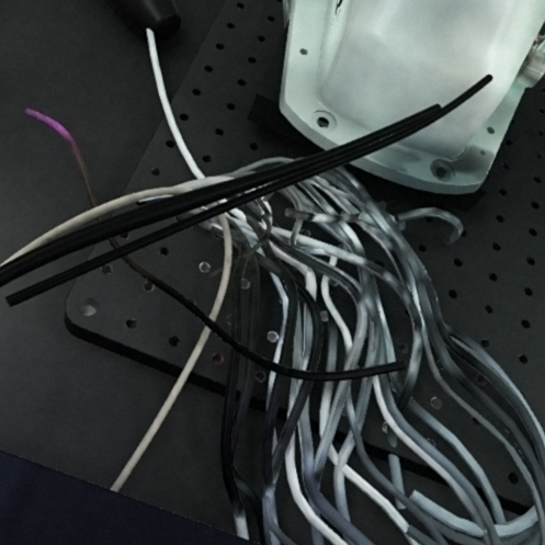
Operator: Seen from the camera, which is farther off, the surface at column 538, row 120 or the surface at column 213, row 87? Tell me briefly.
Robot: the surface at column 538, row 120
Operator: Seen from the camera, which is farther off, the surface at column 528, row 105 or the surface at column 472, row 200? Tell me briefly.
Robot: the surface at column 528, row 105
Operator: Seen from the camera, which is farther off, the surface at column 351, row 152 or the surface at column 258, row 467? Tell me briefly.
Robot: the surface at column 258, row 467
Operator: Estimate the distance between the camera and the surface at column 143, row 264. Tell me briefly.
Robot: I'd estimate 0.386 metres.
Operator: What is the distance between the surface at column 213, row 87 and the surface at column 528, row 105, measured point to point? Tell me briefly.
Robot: About 0.260 metres, straight-line.
